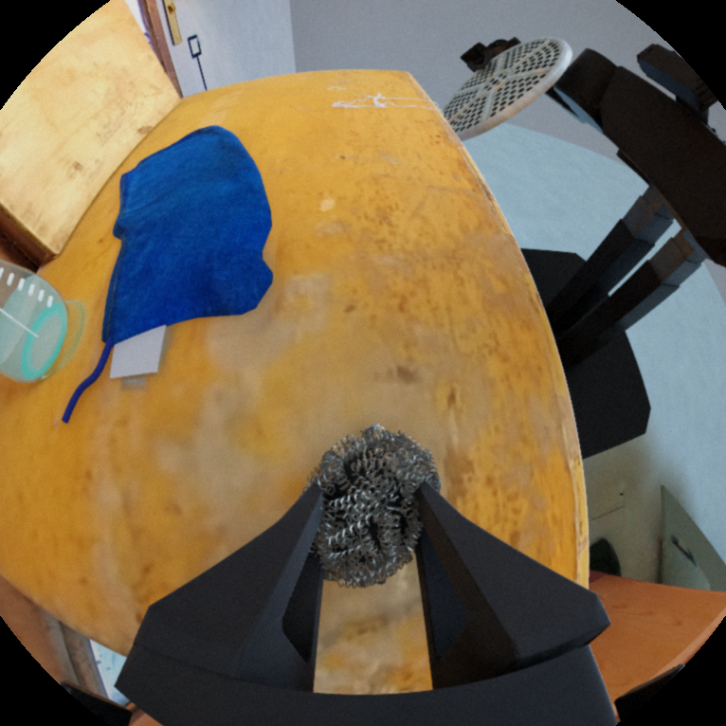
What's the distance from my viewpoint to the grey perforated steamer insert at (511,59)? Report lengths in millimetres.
300 millimetres.
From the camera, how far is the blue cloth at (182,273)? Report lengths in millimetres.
160 millimetres.
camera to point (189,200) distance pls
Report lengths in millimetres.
191 millimetres.
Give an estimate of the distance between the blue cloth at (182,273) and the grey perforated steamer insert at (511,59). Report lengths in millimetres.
632 millimetres.
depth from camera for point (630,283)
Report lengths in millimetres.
376 millimetres.
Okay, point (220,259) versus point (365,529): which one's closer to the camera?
Point (365,529).
